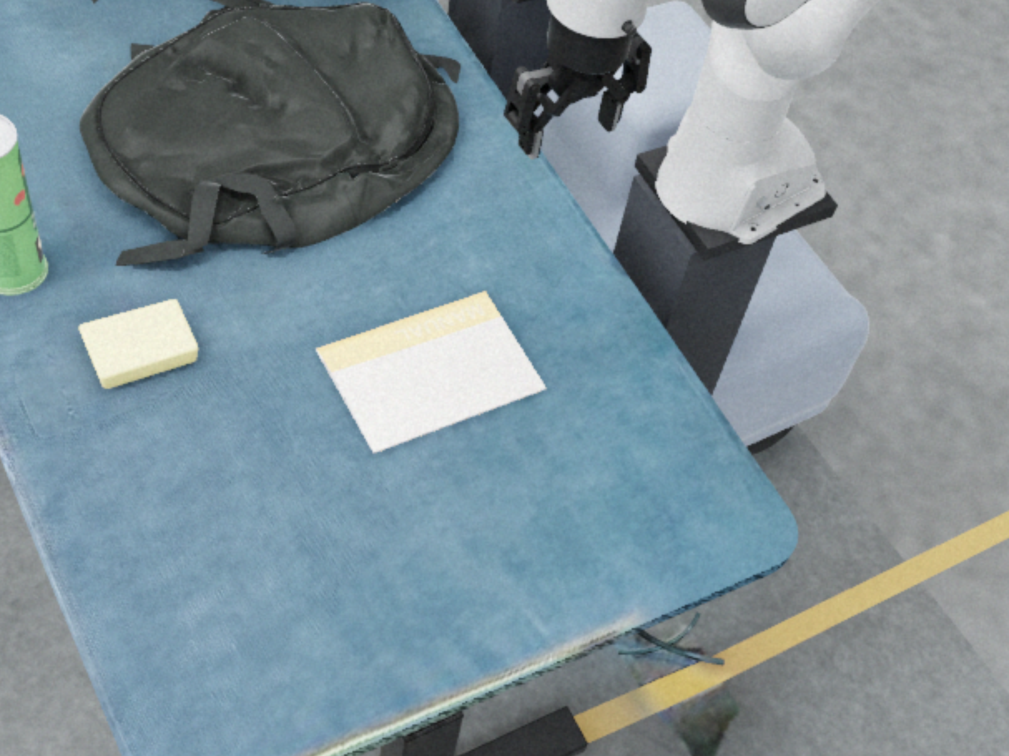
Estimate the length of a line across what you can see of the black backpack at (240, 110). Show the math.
Physical span ~ 43.8 cm
Endpoints: (79, 124), (451, 92)
Span in pixels = sqrt((451 - 79)**2 + (124 - 92)**2) = 373 px
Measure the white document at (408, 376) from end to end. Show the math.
Physical span ~ 21.0 cm
Endpoints: (344, 401), (515, 337)
Span in pixels = sqrt((515 - 344)**2 + (401 - 337)**2) = 183 px
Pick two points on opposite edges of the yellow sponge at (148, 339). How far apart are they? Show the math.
Physical span ~ 10.2 cm
Endpoints: (91, 357), (189, 327)
Span in pixels = sqrt((189 - 91)**2 + (357 - 327)**2) = 102 px
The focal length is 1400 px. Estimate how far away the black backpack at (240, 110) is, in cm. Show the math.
Depth = focal length * physical span / span in pixels = 1400 * 43.8 / 373 = 164.4 cm
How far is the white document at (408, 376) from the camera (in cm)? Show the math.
Depth = focal length * physical span / span in pixels = 1400 * 21.0 / 183 = 160.7 cm
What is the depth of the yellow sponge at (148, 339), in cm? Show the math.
Depth = focal length * physical span / span in pixels = 1400 * 10.2 / 102 = 140.0 cm
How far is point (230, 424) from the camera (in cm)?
146.0
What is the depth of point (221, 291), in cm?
155.6
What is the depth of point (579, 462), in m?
1.517
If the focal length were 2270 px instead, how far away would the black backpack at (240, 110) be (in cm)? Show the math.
Depth = focal length * physical span / span in pixels = 2270 * 43.8 / 373 = 266.6 cm
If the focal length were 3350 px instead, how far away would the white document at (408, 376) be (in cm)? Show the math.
Depth = focal length * physical span / span in pixels = 3350 * 21.0 / 183 = 384.4 cm
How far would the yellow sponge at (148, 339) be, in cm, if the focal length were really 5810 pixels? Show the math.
Depth = focal length * physical span / span in pixels = 5810 * 10.2 / 102 = 581.0 cm
